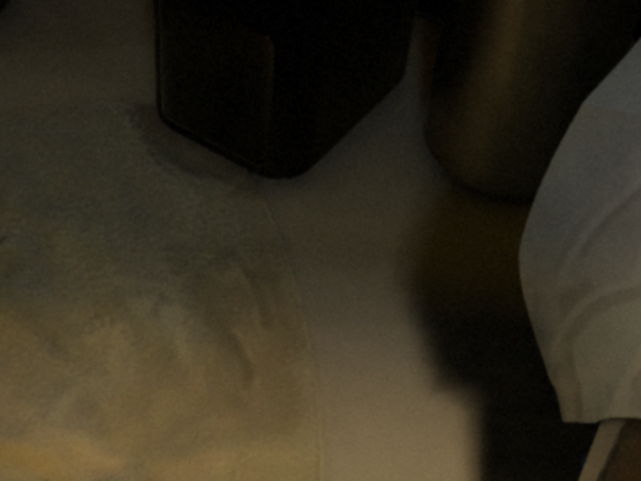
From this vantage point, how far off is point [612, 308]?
35.1 cm

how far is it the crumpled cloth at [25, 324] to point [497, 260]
26.7 cm

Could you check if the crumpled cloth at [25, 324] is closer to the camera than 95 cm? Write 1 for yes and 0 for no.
1

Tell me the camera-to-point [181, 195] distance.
71.5 cm

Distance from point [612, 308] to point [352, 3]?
36.4 cm

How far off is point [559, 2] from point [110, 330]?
28.7 cm

